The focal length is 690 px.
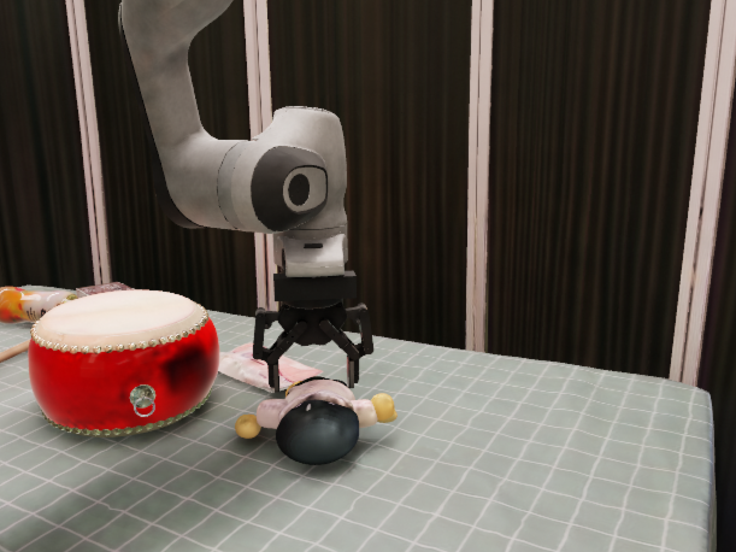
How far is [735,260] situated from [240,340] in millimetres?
751

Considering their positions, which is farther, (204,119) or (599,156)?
(204,119)

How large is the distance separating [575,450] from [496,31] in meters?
0.821

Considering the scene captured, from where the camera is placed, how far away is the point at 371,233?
148.0cm

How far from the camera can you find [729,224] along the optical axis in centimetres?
94.4

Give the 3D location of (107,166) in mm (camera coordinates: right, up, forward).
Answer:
(-656, 275, 1711)

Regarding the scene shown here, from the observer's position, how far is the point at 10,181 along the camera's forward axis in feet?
5.348

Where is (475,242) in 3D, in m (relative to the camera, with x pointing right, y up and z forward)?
(0.217, 0.067, 1.412)

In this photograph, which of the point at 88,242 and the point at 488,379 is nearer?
the point at 488,379

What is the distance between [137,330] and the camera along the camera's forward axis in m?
0.808

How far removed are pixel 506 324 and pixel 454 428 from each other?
1.934 ft

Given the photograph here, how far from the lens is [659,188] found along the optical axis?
103.3cm

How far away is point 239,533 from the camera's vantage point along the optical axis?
0.641 metres

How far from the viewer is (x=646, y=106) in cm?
103.2

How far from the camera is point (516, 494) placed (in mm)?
704

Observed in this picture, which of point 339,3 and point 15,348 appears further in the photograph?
point 339,3

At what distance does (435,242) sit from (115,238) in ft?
2.783
